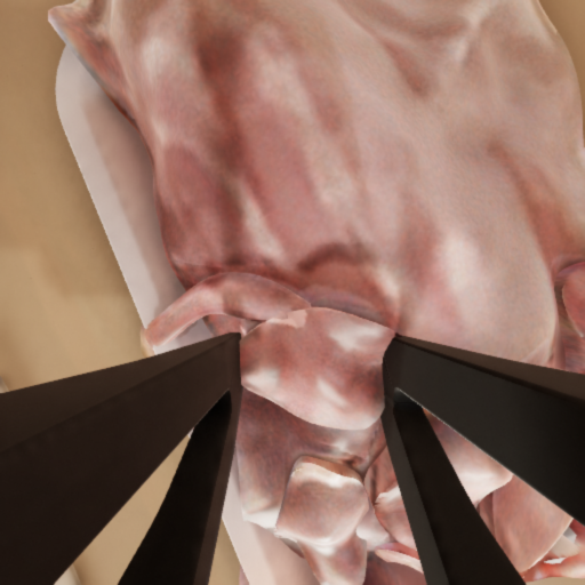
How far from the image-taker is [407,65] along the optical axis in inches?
2.80

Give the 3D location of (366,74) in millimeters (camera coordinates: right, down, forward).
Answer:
(17, -49, 64)

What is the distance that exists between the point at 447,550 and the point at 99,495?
48mm

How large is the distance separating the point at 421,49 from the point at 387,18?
1.8 centimetres

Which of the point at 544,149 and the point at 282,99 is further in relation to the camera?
the point at 544,149

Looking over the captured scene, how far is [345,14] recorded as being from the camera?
0.240 ft

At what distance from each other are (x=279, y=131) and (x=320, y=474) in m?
0.085

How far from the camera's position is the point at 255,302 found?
0.065 metres

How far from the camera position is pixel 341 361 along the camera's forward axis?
0.063 meters

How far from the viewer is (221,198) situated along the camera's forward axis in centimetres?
6.5

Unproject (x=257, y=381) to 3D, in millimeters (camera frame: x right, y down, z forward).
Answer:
(-8, 22, 69)

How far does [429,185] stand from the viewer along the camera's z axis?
2.48 inches

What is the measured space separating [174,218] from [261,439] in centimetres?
7.0

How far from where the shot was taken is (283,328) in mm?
64

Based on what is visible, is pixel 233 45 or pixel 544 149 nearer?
pixel 233 45

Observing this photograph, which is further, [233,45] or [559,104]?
[559,104]

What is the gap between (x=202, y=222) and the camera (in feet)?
0.230

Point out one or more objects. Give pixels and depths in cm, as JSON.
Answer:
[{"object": "white tray", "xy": [86, 111], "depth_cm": 8.3}]
